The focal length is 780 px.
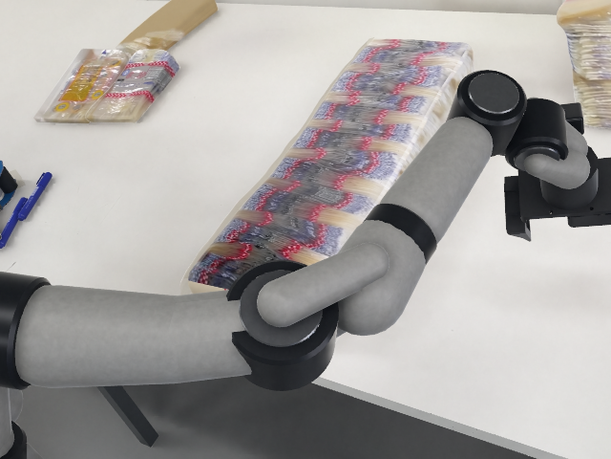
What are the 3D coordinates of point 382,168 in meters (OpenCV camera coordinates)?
(0.117, -0.092, 1.185)

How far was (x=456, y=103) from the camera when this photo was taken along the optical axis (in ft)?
2.313

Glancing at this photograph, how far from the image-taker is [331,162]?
123.3 cm

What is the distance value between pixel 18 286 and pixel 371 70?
93.1 cm

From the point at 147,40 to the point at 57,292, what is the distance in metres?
1.410

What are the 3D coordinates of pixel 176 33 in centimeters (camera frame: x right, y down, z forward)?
(-31.6, -47.6, 189.9)

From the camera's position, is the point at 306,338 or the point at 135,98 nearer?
the point at 306,338

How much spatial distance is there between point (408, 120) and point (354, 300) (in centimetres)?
71.1

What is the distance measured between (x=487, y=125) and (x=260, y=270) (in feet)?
0.812

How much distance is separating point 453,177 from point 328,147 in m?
0.618

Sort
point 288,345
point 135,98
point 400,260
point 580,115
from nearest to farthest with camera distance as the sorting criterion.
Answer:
point 288,345 < point 400,260 < point 580,115 < point 135,98

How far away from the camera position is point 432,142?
683 millimetres

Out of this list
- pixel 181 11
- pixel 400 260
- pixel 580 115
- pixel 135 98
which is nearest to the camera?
pixel 400 260

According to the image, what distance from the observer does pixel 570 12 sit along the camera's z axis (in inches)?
45.92

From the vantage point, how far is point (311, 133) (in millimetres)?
1310

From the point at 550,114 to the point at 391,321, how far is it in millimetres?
266

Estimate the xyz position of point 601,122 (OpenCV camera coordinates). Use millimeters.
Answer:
(484, -174, 1269)

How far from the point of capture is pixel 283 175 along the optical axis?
1.246m

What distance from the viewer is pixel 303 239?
112.0 cm

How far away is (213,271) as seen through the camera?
1121 mm

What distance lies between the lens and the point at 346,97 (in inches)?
53.37

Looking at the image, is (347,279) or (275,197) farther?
(275,197)

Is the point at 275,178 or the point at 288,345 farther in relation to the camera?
the point at 275,178
